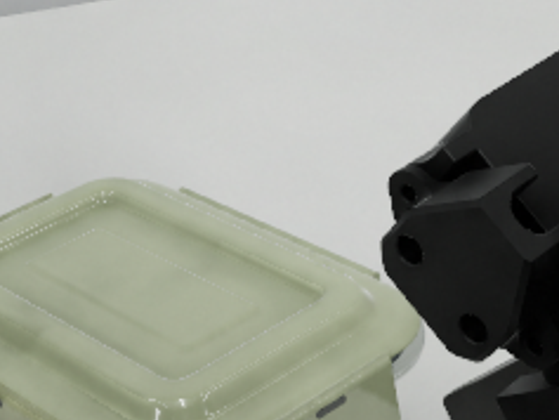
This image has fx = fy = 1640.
> Of the two, point [27, 371] and point [69, 22], which is closest to the camera? Tell me briefly.
Of point [27, 371] and point [69, 22], the shallower in depth is point [27, 371].
> Using depth, how far is point [69, 22] from point [10, 126] in centimeters? Tell me briefly.
In the real scene, point [69, 22] and point [10, 126] are separated by 11.7 cm, point to point.
> Please verify whether the lens is less than 100 cm from point [10, 126].
yes
> Depth of point [126, 1] from the viewer in centimeters? Tell me briefly.
Measured from the camera, point [126, 1] is 81.4 cm away.
> From this vantage point, how far off is point [317, 404] in centimeters? Tell me briefly.
The z-distance from the camera to point [317, 404] is 40.5 cm.
